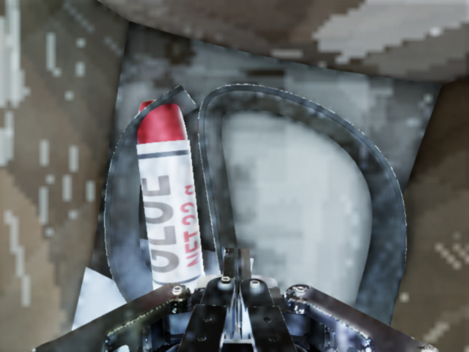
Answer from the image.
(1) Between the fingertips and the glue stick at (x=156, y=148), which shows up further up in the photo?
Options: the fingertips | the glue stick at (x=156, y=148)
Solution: the glue stick at (x=156, y=148)
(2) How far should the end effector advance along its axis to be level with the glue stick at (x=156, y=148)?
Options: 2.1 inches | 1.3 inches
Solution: 1.3 inches
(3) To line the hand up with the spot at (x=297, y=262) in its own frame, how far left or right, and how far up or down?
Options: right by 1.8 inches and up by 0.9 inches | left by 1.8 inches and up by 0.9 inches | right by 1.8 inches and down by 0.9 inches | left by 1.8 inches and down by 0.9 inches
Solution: right by 1.8 inches and down by 0.9 inches
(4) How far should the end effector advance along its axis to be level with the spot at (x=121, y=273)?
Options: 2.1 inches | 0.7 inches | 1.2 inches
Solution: 1.2 inches
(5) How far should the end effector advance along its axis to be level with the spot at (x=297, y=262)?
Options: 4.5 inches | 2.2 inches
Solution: 2.2 inches
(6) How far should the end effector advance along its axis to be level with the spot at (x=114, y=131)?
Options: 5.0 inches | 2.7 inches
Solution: 2.7 inches
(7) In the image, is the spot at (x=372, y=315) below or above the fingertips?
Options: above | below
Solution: below
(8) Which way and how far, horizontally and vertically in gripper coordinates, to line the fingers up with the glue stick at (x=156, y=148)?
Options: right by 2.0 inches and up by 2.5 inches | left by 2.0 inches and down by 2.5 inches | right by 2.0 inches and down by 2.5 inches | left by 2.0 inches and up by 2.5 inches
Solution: left by 2.0 inches and up by 2.5 inches
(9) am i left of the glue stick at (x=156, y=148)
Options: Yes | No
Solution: No
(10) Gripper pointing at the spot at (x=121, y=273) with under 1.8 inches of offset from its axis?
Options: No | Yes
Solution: No
